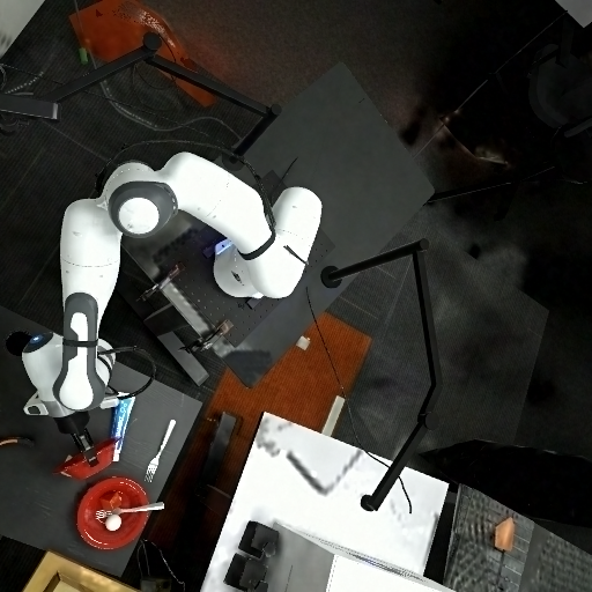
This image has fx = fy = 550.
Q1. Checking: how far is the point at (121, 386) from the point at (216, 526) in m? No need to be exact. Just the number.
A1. 1.1

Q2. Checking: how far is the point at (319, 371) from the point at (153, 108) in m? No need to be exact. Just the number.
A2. 1.4

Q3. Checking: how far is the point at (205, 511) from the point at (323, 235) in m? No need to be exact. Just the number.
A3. 1.3

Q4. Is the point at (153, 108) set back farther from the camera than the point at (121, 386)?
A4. yes

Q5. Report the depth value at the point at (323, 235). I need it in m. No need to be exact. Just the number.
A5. 1.7

